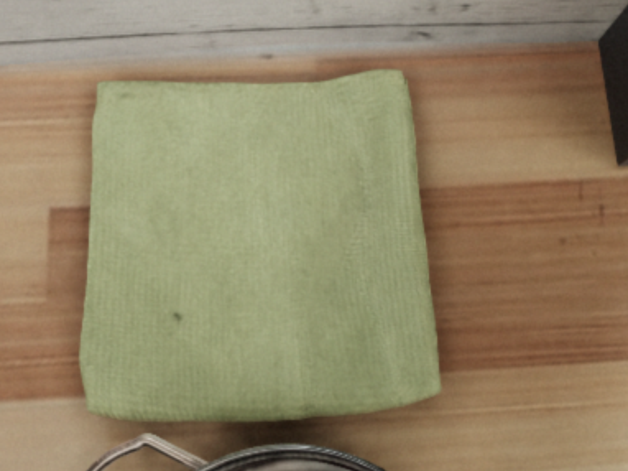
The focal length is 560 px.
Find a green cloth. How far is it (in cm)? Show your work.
Location: (222, 292)
Opposite edges: (248, 84), (262, 421)
Size in the image = √((262 − 248)² + (421 − 84)²) = 337 px
Physical size ≈ 10.7 cm
Depth = focal length × physical size ÷ size in the image = 560 × 10.7 ÷ 337 = 17.8 cm
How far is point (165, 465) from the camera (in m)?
0.170
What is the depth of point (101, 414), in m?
0.165
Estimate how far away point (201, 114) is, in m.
0.183
